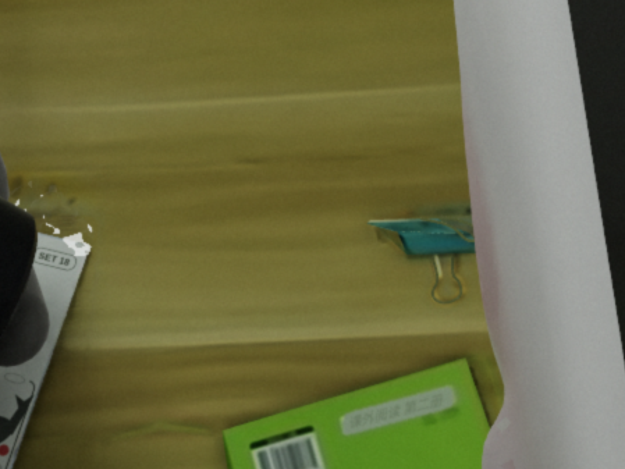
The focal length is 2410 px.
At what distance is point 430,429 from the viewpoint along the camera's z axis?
1.484 metres

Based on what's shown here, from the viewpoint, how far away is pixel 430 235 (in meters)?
1.519

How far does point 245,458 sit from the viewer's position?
1491 millimetres

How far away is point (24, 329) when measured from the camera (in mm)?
968

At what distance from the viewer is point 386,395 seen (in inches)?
58.87

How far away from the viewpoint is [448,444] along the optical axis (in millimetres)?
1479

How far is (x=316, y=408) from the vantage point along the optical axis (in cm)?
149.8

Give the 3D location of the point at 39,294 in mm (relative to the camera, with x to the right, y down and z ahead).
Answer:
(-112, 25, 984)

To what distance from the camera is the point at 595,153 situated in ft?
7.708

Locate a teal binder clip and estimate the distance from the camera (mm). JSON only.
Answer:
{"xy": [418, 235], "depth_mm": 1521}
